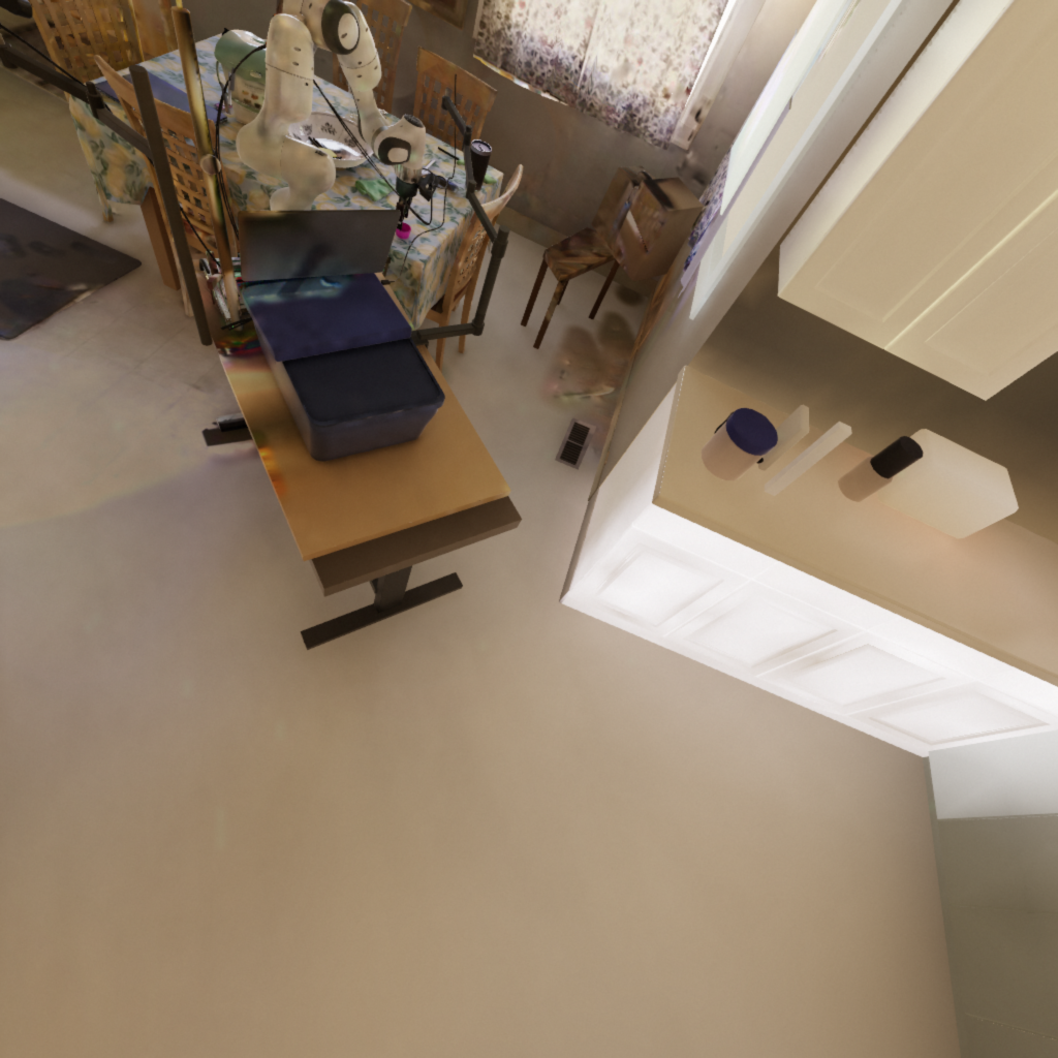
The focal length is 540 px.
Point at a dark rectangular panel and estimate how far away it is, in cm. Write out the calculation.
Location: (330, 259)
Opposite edges: (235, 288), (375, 274)
Span in the image = sqrt((375 - 235)^2 + (288 - 274)^2) = 141 px
Physical span: about 37.8 cm
Depth = focal length * physical span / span in the image = 540 * 37.8 / 141 = 144.8 cm
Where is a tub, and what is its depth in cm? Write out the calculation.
Location: (358, 405)
Opposite edges: (282, 394), (424, 360)
Span in the image = sqrt((424 - 282)^2 + (394 - 360)^2) = 146 px
Physical span: about 40.0 cm
Depth = focal length * physical span / span in the image = 540 * 40.0 / 146 = 147.9 cm
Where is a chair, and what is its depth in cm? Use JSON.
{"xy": [448, 301], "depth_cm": 234.5}
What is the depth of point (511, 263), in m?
3.475
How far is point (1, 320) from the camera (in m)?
2.210
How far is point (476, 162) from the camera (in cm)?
224.3
